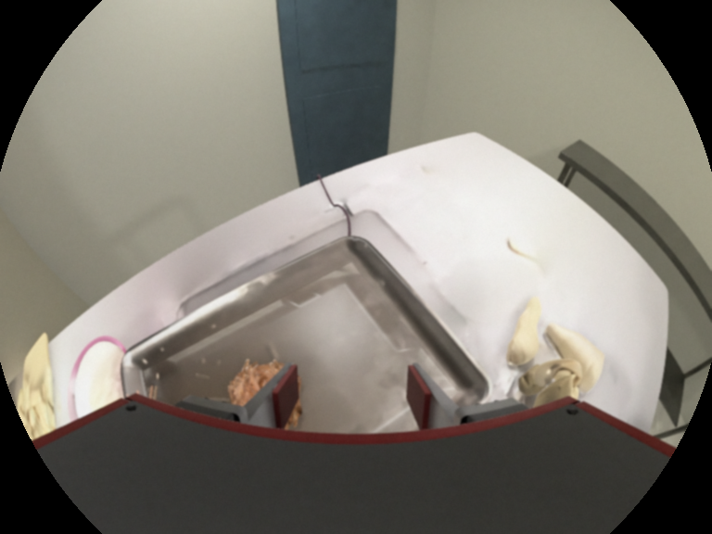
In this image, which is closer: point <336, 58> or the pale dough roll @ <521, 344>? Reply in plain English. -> For point <336, 58> versus the pale dough roll @ <521, 344>, closer to the camera is the pale dough roll @ <521, 344>.
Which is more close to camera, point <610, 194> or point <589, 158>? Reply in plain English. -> Point <610, 194> and point <589, 158> differ in depth, and the closer of them is point <610, 194>.
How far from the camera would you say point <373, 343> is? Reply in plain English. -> The estimated depth of point <373, 343> from the camera is 232 millimeters.
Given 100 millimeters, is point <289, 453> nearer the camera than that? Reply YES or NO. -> YES
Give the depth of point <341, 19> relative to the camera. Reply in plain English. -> From the lens, point <341, 19> is about 1062 millimeters away.
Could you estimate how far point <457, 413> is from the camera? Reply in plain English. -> The estimated depth of point <457, 413> from the camera is 72 millimeters.
